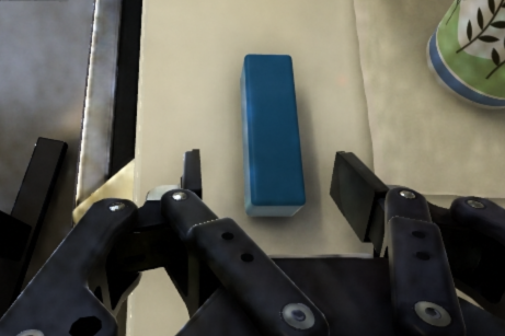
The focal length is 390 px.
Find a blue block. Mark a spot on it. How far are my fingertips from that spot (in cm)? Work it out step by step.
Where the fingertips would meet: at (264, 168), depth ~ 17.2 cm
Blue block: at (271, 190), depth ~ 16.6 cm
Forward = object depth - fingertip depth = 16.6 - 17.2 = -0.6 cm
Right of the fingertips ~ 0.2 cm
Down from the fingertips ~ 0.9 cm
Straight-line distance = sqrt(forward**2 + right**2 + down**2) = sqrt((-0.6)**2 + 0.2**2 + 0.9**2) = 1.1 cm
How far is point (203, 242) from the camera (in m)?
0.09
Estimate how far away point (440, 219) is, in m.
0.12
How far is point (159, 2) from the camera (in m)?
0.23
